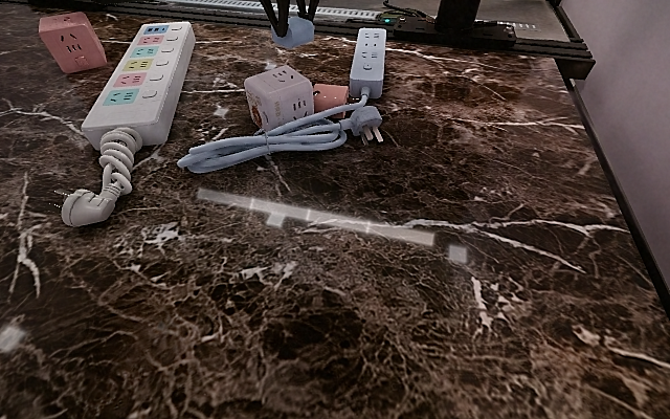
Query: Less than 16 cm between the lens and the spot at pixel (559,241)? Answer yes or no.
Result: no
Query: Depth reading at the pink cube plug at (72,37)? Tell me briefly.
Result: Somewhere near 45.3 cm.
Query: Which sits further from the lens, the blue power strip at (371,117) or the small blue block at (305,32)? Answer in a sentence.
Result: The small blue block sits farther back.
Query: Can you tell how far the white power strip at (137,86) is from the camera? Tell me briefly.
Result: Around 39.1 cm.
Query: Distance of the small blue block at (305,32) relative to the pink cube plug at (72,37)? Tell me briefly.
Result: Looks like 33.2 cm.
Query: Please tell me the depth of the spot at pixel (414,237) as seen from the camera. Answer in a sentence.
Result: It's roughly 27.8 cm from the lens.
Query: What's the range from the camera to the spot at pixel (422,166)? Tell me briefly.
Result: 34.0 cm or so.
